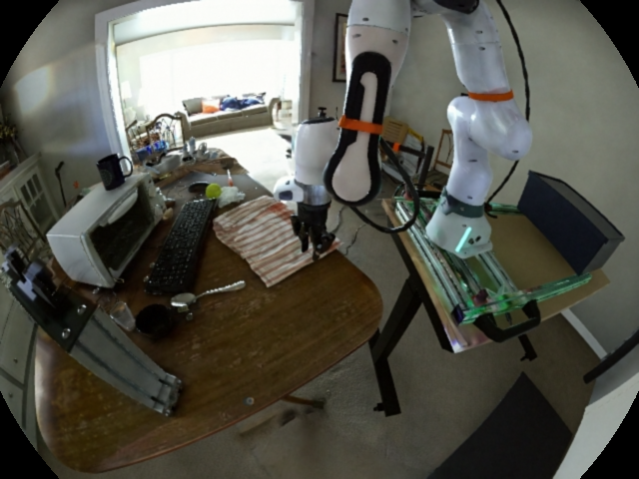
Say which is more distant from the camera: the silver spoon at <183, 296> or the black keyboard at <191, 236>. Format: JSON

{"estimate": "black keyboard"}

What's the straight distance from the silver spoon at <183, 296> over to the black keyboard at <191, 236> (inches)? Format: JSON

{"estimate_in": 9.2}

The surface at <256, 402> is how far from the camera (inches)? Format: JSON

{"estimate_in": 14.6}

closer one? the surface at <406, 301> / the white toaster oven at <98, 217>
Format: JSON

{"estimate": "white toaster oven at <98, 217>"}

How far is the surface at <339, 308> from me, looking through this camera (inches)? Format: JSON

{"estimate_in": 22.0}

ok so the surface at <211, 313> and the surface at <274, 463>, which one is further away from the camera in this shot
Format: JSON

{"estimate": "surface at <274, 463>"}

